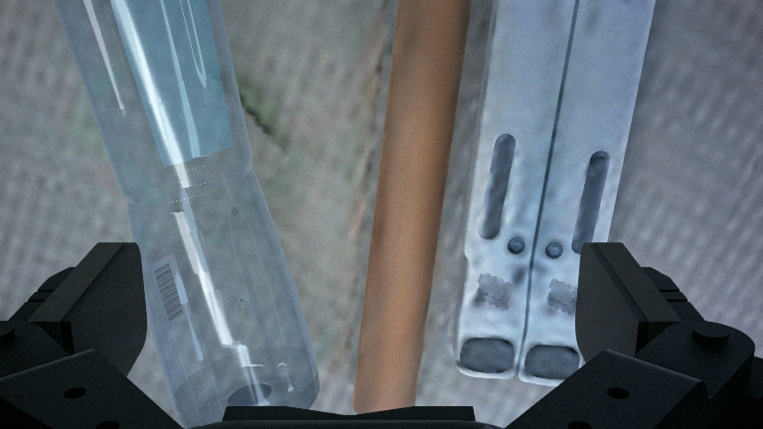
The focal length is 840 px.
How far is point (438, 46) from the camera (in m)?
0.320
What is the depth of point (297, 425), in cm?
9.9
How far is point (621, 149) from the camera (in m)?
0.345
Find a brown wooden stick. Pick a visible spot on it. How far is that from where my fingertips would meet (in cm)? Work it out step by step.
Where the fingertips would meet: pixel (361, 275), depth ≈ 17.0 cm
Brown wooden stick: pixel (413, 71), depth ≈ 32.4 cm
Forward = object depth − fingertip depth = 32.4 − 17.0 = 15.4 cm
Right of the fingertips ≈ 1.6 cm
Down from the fingertips ≈ -6.8 cm
Total distance = √(forward² + right² + down²) = √(15.4² + 1.6² + (-6.8)²) = 16.9 cm
